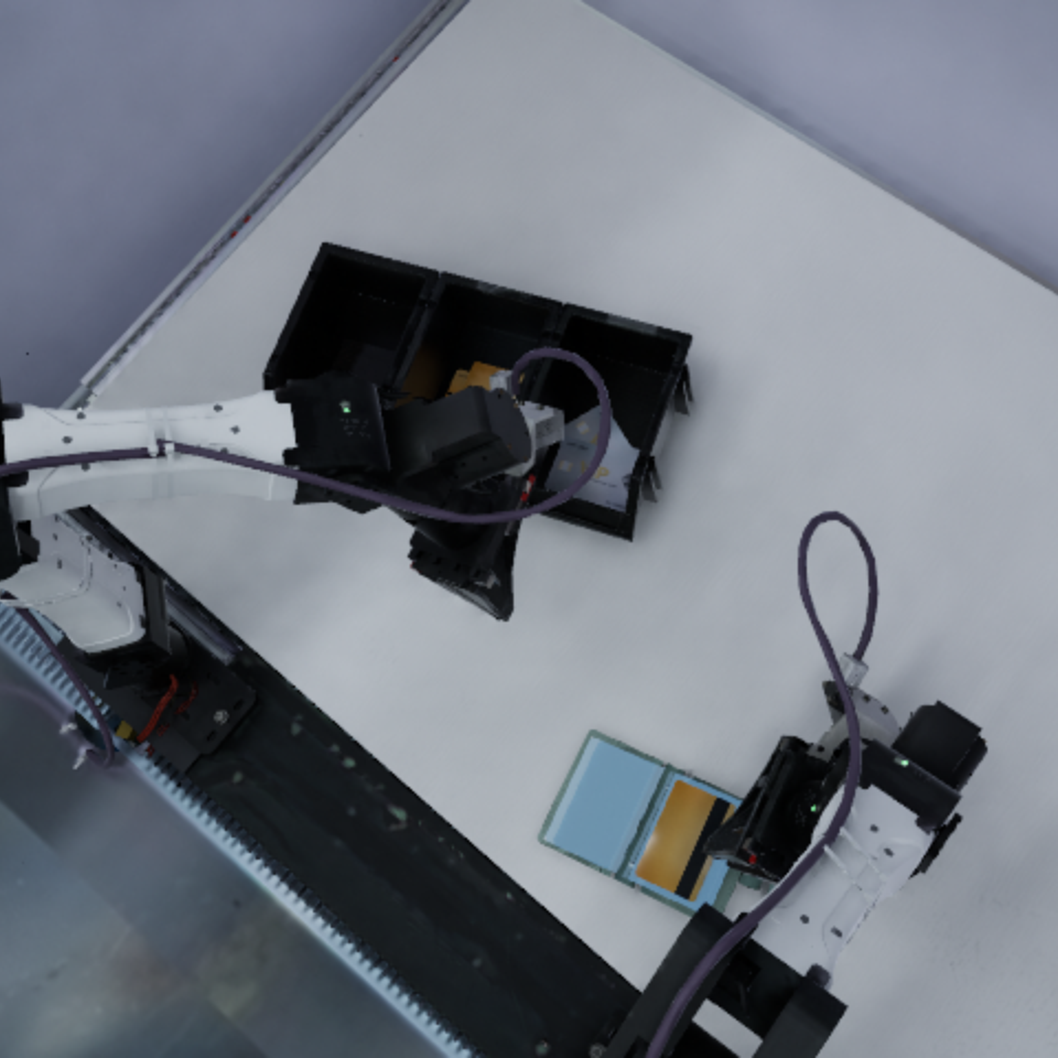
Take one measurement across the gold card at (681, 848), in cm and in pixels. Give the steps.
Physical span ≈ 8.5 cm
Endpoints: (664, 888), (707, 792)
Apparent span = √((707 − 664)² + (888 − 792)²) = 105 px
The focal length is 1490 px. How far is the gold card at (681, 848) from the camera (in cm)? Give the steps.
Depth = focal length × physical span / apparent span = 1490 × 8.5 / 105 = 120.6 cm
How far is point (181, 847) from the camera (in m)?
1.29
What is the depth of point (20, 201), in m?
1.33
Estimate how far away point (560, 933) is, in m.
1.22
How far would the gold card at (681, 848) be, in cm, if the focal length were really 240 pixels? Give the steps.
Depth = focal length × physical span / apparent span = 240 × 8.5 / 105 = 19.4 cm
